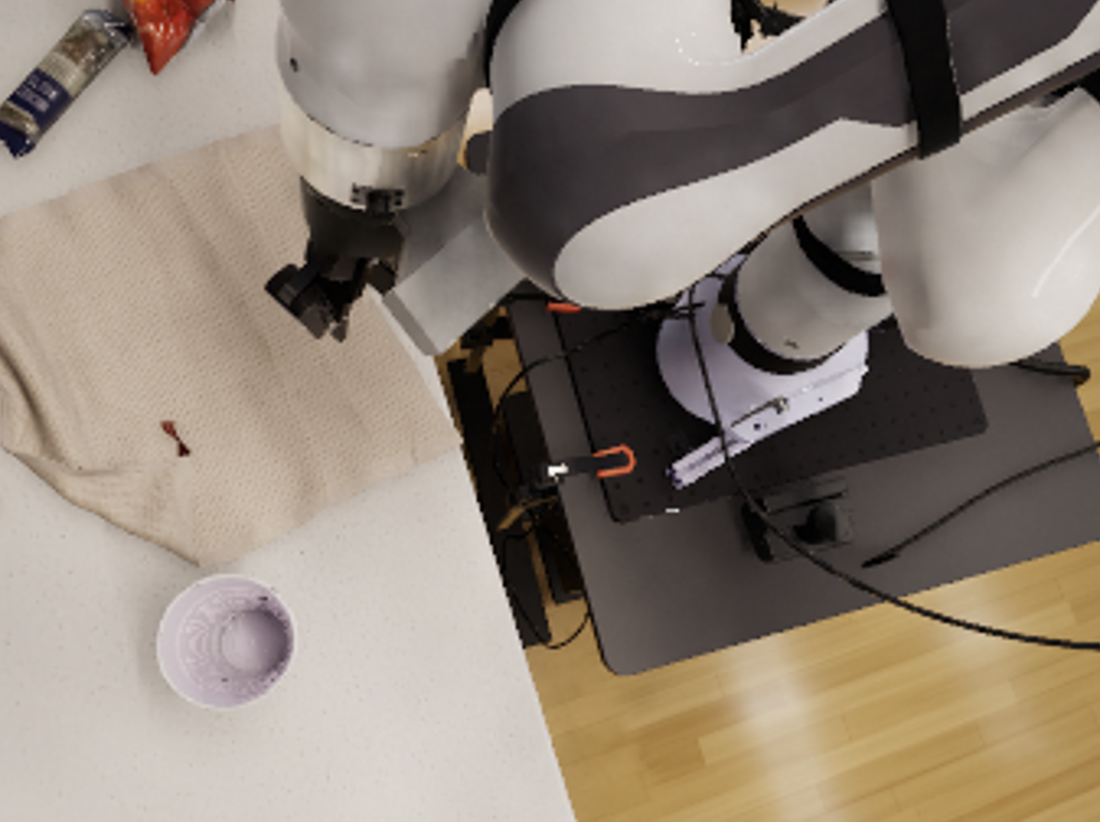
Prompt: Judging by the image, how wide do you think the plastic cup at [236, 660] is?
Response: 95 mm.

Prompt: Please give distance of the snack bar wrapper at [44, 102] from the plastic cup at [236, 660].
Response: 505 mm.

